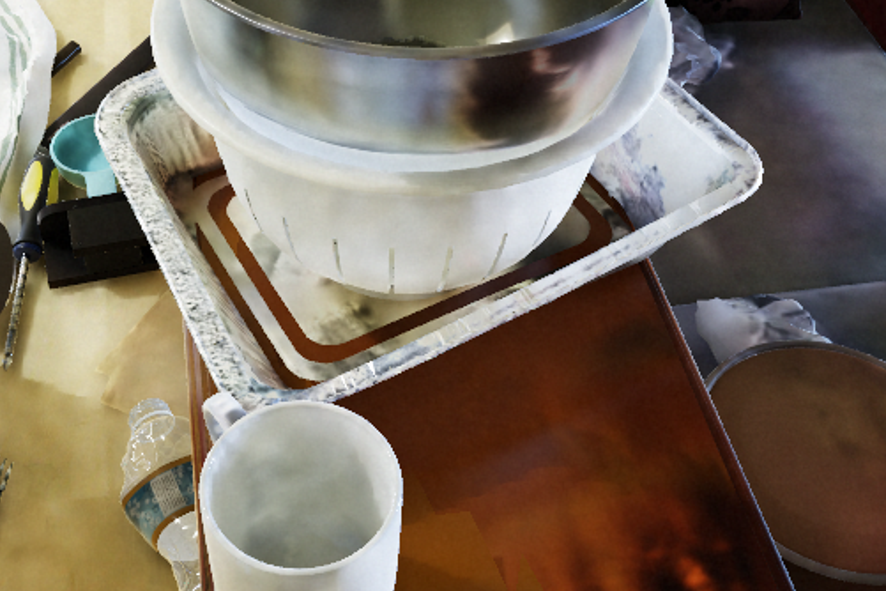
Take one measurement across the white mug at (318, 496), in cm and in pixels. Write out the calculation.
Actual size ≈ 8.1 cm
Edges: (200, 496), (401, 496)
Size in the image = 401 - 200 = 201 px
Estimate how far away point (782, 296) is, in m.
1.51
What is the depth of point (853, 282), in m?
1.55
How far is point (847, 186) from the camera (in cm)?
164.6
